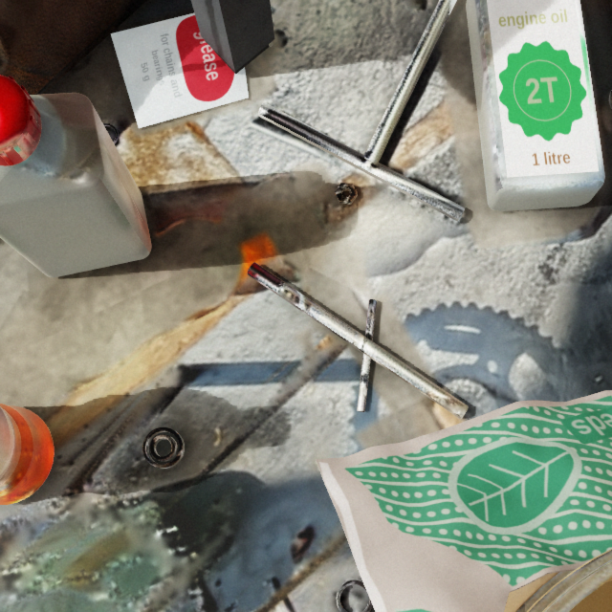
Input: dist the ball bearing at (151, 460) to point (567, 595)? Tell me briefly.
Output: That's roughly 362 mm.
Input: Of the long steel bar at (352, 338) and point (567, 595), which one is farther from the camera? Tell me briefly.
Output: The long steel bar at (352, 338) is further.
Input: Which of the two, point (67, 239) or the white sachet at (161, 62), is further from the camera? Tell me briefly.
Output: I'd go with the white sachet at (161, 62).
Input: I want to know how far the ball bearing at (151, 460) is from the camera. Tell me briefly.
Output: Approximately 637 mm.
